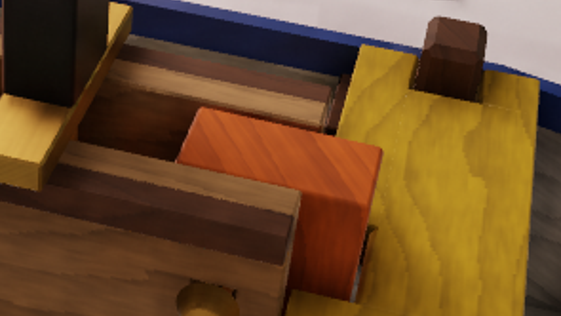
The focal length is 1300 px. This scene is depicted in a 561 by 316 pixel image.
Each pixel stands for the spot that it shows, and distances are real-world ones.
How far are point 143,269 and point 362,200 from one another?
0.030 metres

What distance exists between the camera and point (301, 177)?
169 millimetres

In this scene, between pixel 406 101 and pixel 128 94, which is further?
pixel 406 101

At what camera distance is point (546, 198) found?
23.5 cm

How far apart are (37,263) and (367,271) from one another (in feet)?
0.148

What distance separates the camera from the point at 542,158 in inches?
9.10

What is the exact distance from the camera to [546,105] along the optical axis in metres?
0.225

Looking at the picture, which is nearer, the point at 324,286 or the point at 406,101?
the point at 324,286

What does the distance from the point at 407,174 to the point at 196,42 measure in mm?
55

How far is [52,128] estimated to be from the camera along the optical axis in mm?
162

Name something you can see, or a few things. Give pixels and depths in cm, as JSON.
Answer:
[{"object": "orange block", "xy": [314, 166], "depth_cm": 17.1}]

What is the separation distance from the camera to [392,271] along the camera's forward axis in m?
0.180

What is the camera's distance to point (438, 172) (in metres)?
0.199

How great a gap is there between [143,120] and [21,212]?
2.3 centimetres

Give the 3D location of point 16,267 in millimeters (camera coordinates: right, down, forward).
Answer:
(-36, 15, 176)

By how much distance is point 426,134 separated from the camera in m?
0.207

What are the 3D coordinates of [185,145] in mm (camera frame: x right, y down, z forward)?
(-13, -2, 171)
